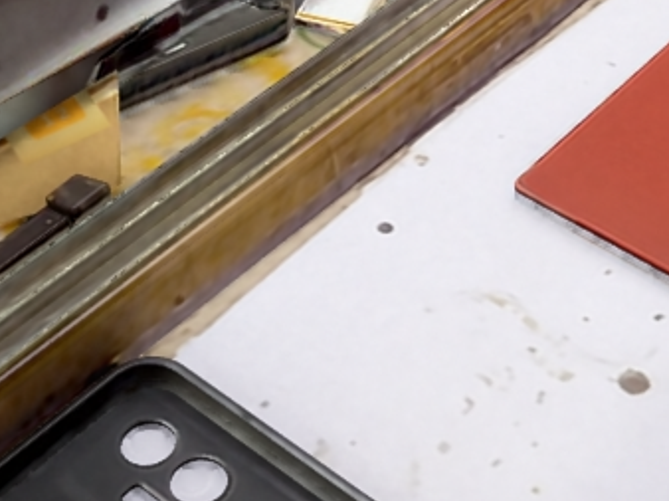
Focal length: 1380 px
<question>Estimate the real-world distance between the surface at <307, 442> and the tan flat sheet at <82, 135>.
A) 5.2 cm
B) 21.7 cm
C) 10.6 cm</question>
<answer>C</answer>
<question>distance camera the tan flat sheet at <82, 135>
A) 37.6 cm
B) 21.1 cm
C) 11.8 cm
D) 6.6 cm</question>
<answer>A</answer>
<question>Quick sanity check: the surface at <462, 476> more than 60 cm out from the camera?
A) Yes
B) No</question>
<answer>B</answer>
